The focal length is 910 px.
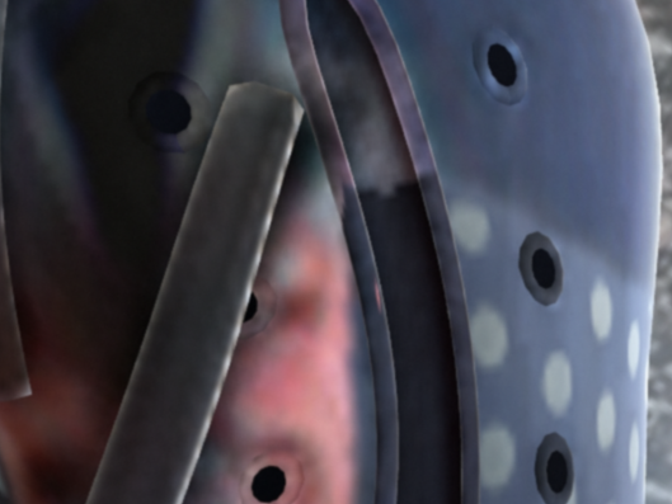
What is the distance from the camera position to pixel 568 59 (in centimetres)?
7.5

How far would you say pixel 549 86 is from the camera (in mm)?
75

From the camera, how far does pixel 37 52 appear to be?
0.07m

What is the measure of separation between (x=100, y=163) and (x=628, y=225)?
4.6cm

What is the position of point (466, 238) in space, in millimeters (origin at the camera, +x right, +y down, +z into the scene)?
(10, -1, 73)

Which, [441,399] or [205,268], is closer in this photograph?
[205,268]

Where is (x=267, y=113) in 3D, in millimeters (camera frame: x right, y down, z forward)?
(-4, -8, 53)

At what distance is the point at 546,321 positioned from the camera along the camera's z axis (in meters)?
0.08

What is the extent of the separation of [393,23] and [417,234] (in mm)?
17

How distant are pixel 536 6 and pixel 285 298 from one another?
31mm

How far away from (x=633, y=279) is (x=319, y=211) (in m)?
0.03

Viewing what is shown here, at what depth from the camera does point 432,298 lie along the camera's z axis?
0.247ft

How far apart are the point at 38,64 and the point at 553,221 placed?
43mm

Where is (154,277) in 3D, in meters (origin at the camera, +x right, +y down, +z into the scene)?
(-0.014, 0.002, 0.069)

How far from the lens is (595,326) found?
8.0 centimetres

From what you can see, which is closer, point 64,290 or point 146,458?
point 146,458

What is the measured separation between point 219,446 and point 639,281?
4.1 centimetres

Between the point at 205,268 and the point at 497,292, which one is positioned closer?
the point at 205,268

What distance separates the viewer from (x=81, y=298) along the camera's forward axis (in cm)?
7.0

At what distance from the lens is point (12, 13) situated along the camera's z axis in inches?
2.52

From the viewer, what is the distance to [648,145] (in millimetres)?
85
